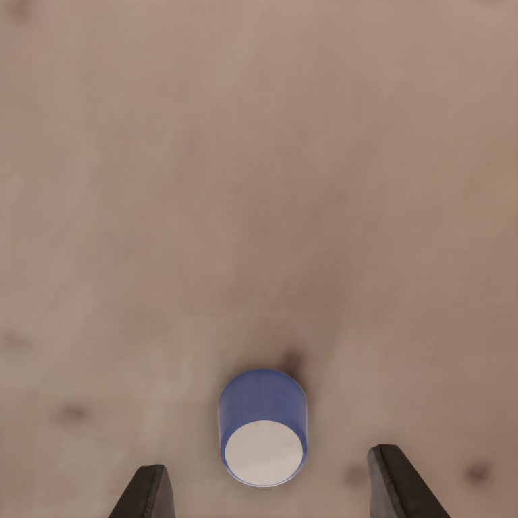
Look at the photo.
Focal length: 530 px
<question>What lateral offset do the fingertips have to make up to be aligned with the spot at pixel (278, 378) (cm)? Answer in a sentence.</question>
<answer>Seen from the wrist camera, the spot at pixel (278, 378) is offset from the fingertips by 0.3 centimetres right.</answer>
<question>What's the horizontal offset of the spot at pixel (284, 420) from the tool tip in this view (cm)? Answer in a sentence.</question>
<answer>Centering the tool tip on the spot at pixel (284, 420) calls for a sideways translation of 0.3 centimetres right.</answer>
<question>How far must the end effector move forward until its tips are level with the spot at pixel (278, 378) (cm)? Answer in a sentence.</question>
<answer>To be level with the spot at pixel (278, 378), the gripper must still advance 1.8 centimetres.</answer>
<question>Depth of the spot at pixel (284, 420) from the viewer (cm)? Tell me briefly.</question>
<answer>The spot at pixel (284, 420) sits 10.1 centimetres from the camera.</answer>
